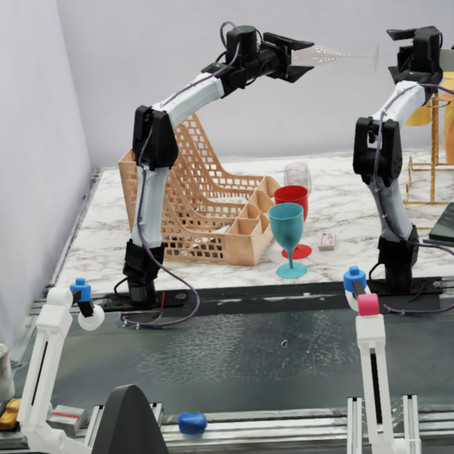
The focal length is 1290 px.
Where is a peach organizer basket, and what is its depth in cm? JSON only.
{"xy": [241, 247], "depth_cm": 317.8}
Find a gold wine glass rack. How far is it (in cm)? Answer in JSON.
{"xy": [434, 127], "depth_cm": 318.5}
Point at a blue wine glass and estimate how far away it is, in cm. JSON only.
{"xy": [289, 234], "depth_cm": 306.5}
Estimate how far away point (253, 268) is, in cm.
318.8
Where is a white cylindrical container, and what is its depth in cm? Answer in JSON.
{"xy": [2, 391], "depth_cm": 276.9}
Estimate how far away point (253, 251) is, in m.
3.180
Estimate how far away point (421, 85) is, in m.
2.884
